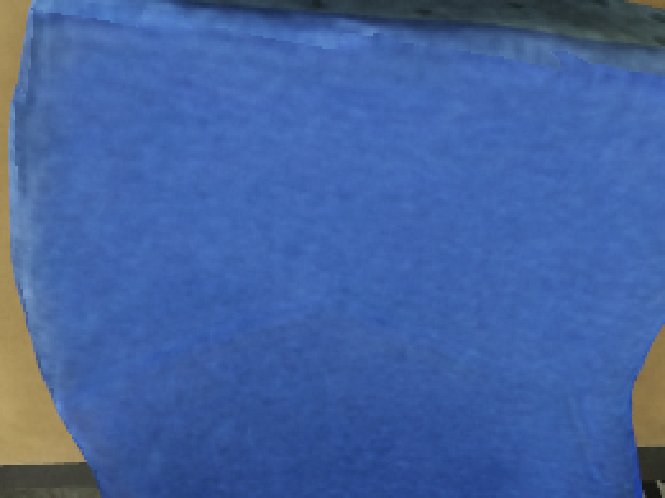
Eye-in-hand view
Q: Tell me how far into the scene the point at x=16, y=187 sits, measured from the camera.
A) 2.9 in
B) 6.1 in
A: A
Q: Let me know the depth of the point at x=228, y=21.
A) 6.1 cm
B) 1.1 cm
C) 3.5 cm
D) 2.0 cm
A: A
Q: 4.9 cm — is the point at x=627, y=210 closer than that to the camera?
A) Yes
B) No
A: B
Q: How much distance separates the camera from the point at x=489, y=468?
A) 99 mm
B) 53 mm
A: A
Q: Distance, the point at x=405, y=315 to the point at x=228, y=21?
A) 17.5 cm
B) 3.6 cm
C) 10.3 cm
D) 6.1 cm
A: B
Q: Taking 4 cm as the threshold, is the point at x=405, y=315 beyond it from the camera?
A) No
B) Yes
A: B
